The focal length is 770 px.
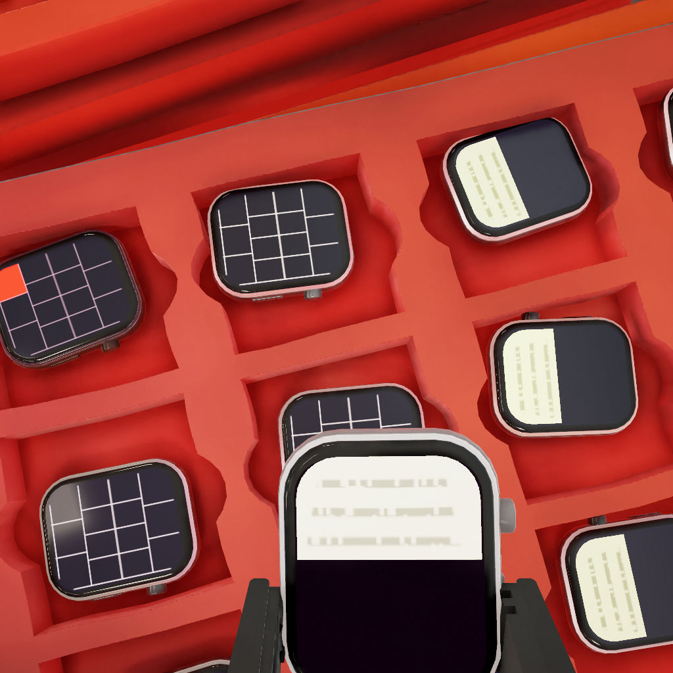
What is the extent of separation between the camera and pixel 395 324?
264mm

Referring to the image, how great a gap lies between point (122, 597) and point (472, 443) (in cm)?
17.1

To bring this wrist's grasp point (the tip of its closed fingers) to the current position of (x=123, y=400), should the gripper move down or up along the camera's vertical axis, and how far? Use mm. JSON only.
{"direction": "up", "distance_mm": 32}

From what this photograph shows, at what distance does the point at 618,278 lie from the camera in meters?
0.268

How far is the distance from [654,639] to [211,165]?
0.221 m

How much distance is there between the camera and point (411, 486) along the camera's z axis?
0.142 m

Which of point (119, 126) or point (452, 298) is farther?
point (119, 126)

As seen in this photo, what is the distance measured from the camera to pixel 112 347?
269mm

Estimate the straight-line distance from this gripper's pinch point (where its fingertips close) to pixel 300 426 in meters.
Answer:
0.119

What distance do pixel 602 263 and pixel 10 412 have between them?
0.209m

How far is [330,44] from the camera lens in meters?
0.304

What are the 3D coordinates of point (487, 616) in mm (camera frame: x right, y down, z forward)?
(28, 51, 141)

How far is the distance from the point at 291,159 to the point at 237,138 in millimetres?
21

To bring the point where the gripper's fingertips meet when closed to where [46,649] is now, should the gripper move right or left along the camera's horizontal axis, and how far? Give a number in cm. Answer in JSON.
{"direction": "left", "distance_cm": 10.3}

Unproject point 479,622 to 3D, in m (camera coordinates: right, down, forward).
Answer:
(0.026, 0.053, 0.141)

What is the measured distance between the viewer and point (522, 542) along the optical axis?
0.832 feet

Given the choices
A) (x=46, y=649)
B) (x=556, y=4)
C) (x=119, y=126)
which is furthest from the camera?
(x=556, y=4)

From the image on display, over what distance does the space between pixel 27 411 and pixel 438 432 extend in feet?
0.545

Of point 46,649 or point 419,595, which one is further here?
point 46,649

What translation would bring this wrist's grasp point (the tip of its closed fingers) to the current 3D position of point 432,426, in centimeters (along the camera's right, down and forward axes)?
(2.4, -2.1, 12.9)

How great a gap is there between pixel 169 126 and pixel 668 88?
0.199 metres

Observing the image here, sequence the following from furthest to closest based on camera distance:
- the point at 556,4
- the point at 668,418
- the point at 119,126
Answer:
1. the point at 556,4
2. the point at 119,126
3. the point at 668,418

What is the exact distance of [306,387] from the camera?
0.278m

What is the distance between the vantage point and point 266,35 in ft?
0.939

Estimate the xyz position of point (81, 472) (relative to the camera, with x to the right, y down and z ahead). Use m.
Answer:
(-0.088, 0.047, 0.263)

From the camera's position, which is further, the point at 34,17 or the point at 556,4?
the point at 556,4

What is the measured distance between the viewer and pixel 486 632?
0.461 ft
